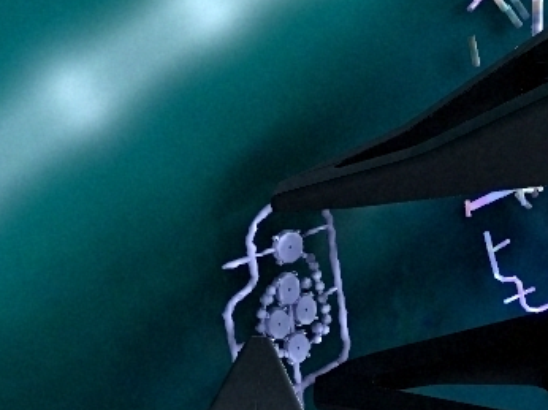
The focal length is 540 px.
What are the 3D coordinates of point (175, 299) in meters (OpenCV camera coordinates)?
(-0.026, 0.025, 0.137)

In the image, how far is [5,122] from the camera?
0.362 ft

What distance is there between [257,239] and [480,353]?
0.214 feet

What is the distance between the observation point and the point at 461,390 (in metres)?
0.21

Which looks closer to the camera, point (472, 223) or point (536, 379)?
point (536, 379)

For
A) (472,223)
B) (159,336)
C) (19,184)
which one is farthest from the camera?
(472,223)

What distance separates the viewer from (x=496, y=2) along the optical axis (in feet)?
0.59

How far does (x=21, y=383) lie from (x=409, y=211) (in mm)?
124

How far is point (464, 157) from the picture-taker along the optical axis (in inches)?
3.83

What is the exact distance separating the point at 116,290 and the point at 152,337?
0.054ft

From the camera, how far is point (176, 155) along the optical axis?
13.2 cm

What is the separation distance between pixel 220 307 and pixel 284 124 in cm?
5.2

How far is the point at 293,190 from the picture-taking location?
11.6 centimetres

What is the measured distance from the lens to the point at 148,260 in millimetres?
131

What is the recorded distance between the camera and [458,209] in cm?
19.0

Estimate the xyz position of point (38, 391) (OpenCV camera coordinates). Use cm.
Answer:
(-5.5, 4.4, 12.0)

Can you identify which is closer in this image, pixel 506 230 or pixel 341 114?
pixel 341 114
